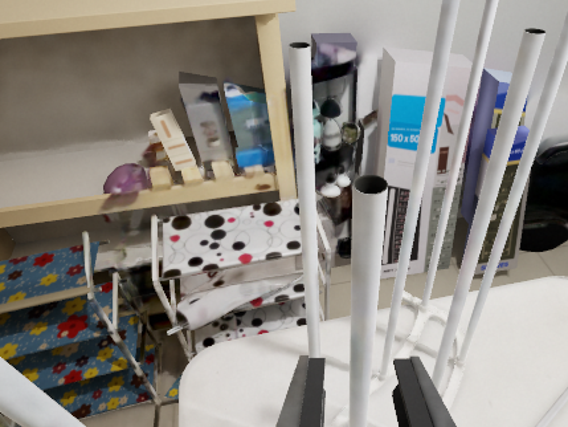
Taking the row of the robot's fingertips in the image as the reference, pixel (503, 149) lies above it.
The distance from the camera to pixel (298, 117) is 10.0 in.
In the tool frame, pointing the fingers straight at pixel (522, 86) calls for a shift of 3.9 in to the right and 5.5 in up.
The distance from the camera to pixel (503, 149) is 11.2 in.
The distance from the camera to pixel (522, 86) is 10.1 in.
